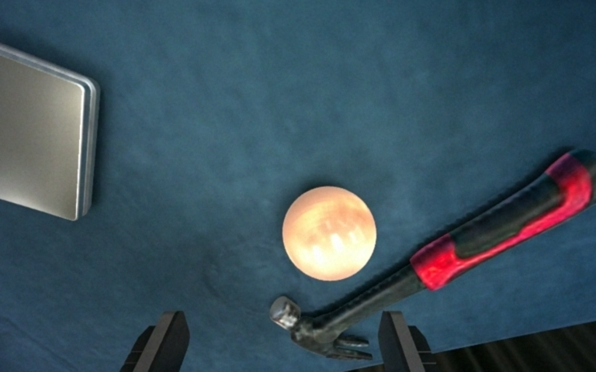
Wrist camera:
Input: Estimate the camera's range to the ball @ (326, 242).
Output: 15.1 cm.
Input: Where along the depth axis is the point at (265, 212), counting from the camera?
Output: 21.1 cm.
Input: What is the distance between the point at (424, 235) and the point at (559, 131), measured point to point?
Output: 11.3 cm.
Input: Where along the depth axis is the point at (230, 77), counting from the camera?
Output: 16.6 cm.
Input: The point at (558, 97) is how far from the camera?
Output: 17.1 cm.
Input: Checking: how far is the point at (212, 177) from my camera right now?
Output: 19.7 cm.
